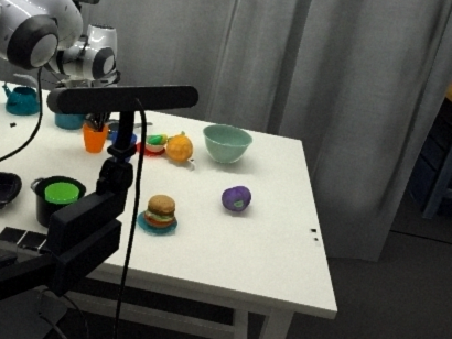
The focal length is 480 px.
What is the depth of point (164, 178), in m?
1.424
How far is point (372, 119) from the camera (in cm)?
216.6
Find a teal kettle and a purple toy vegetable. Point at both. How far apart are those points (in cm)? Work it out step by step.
Teal kettle: pixel (24, 99), depth: about 164.0 cm
Purple toy vegetable: pixel (234, 197), depth: about 129.6 cm
Difference across the image: about 75.7 cm
Depth difference = 164.0 - 129.6 = 34.4 cm
Distance = sqrt(difference across the image^2 + depth difference^2) = sqrt(75.7^2 + 34.4^2) = 83.1 cm
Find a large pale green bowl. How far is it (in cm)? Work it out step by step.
Location: (229, 138)
Edges: (205, 144), (251, 144)
Apparent span = 251 - 205 = 46 px
Real span: about 15.9 cm
Distance from the camera = focal length * real span / apparent span = 480 * 15.9 / 46 = 165.9 cm
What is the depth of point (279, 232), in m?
1.266
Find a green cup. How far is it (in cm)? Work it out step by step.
Location: (52, 190)
Edges: (45, 193), (77, 193)
Apparent span = 77 - 45 = 32 px
Real span: about 7.6 cm
Distance from the camera = focal length * real span / apparent span = 480 * 7.6 / 32 = 114.0 cm
